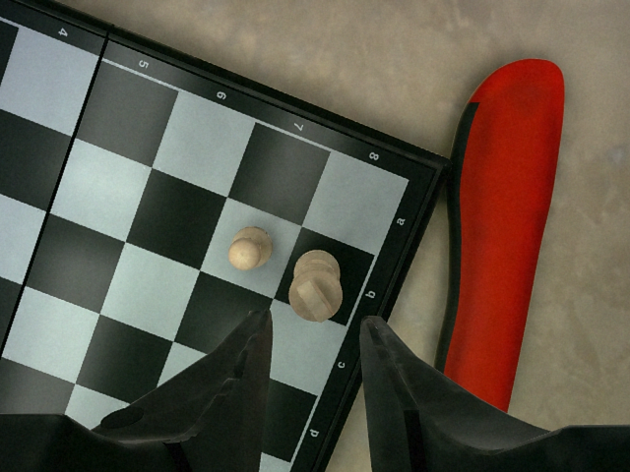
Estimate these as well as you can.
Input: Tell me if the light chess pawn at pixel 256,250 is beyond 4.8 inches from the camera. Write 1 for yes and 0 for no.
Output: 1
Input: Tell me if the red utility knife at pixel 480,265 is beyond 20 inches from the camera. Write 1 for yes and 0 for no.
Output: 0
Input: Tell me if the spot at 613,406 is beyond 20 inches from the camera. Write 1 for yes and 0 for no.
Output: 0
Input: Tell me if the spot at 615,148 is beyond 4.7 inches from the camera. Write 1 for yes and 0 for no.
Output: 1
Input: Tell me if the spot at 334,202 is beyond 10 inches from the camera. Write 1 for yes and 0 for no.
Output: 0
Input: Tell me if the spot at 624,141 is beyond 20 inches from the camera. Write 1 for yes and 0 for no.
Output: 0
